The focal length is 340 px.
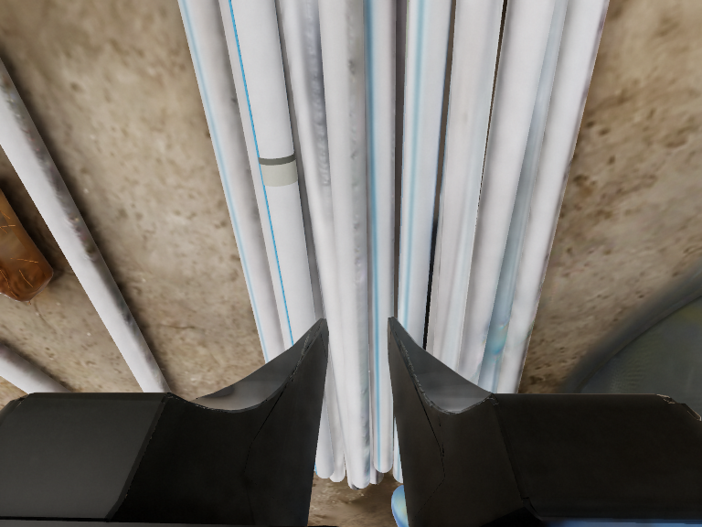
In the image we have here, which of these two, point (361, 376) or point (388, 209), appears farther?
point (361, 376)

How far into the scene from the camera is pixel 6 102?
0.529 ft

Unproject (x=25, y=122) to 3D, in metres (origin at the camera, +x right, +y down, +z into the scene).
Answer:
(-0.160, -0.069, 0.169)

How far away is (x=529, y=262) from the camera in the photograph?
0.195 meters

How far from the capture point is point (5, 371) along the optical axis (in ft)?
0.851

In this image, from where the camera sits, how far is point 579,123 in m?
0.156

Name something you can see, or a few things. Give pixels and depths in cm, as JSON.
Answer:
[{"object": "long white pipe", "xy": [251, 38], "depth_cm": 12.9}, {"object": "stacked pipe", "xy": [429, 18], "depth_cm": 12.4}]

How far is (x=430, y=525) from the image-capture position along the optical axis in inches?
2.75

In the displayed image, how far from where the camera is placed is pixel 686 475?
0.095ft

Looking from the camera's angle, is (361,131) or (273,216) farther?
(273,216)

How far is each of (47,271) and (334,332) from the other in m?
0.184

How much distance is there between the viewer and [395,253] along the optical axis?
196 millimetres

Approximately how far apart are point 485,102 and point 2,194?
26.0 centimetres

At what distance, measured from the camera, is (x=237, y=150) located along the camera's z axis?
0.550 ft

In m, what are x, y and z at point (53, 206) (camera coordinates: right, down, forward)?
(-0.162, -0.031, 0.186)

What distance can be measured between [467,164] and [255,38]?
9.9 centimetres

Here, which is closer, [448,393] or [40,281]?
[448,393]

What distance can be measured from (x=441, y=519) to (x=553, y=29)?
0.171 metres
